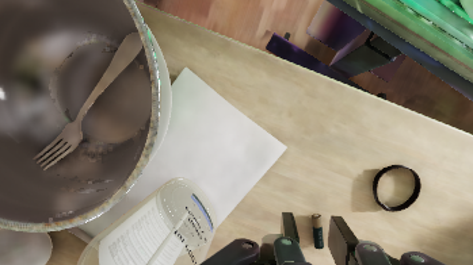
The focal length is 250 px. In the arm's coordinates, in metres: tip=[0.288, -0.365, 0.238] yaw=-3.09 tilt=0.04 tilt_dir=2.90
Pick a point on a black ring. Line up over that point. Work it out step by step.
Black ring: at (416, 179)
Spot straight below the gripper: (284, 165)
Gap right in the picture ≈ 0.176 m
Gap up in the picture ≈ -0.008 m
Picture right, in the arm's axes = (cos(yaw), sin(yaw)) = (cos(-3.09), sin(-3.09)) = (-0.999, -0.052)
Picture up, in the arm's axes = (-sin(yaw), cos(yaw)) = (0.052, -0.999)
Move = gap right * picture right + gap up * picture up = 0.176 * (-0.999, -0.052) + (-0.008) * (0.052, -0.999) = (-0.176, -0.001) m
New position = tip + move = (0.288, -0.365) + (-0.176, -0.001) = (0.112, -0.366) m
Distance to move = sqrt((-0.176)^2 + (-0.001)^2) = 0.176 m
Lined up already (within 0.02 m)? 0.176 >= 0.02, so no
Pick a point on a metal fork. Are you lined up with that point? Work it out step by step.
Metal fork: at (75, 130)
Spot straight below the gripper: (284, 165)
Gap right in the picture ≈ -0.265 m
Gap up in the picture ≈ 0.037 m
Picture right, in the arm's axes = (cos(yaw), sin(yaw)) = (cos(-3.09), sin(-3.09)) = (-0.999, -0.052)
Picture up, in the arm's axes = (-sin(yaw), cos(yaw)) = (0.052, -0.999)
Move = gap right * picture right + gap up * picture up = -0.265 * (-0.999, -0.052) + 0.037 * (0.052, -0.999) = (0.267, -0.023) m
New position = tip + move = (0.288, -0.365) + (0.267, -0.023) = (0.555, -0.388) m
Distance to move = sqrt(0.267^2 + (-0.023)^2) = 0.268 m
Lined up (within 0.02 m)? 0.268 >= 0.02, so no
